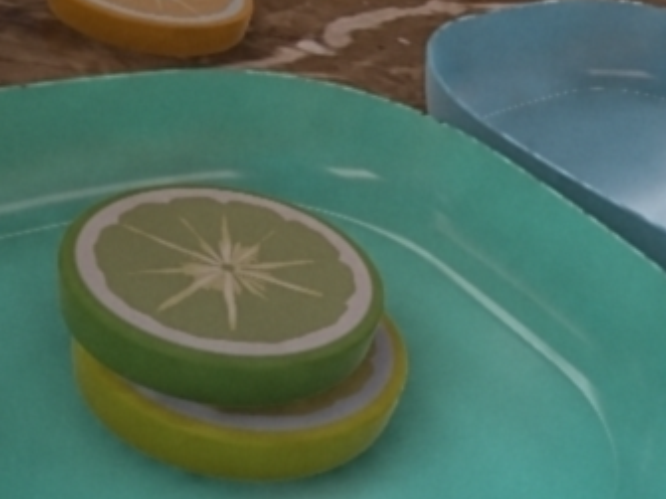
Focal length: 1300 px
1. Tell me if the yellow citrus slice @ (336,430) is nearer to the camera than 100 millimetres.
no
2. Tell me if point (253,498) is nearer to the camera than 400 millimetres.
yes
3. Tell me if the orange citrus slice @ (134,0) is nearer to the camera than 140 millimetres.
no
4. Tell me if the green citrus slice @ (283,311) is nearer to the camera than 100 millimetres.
no
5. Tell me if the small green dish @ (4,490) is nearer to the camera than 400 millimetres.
yes
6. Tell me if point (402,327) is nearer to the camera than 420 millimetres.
yes
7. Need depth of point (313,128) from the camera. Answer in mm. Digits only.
266
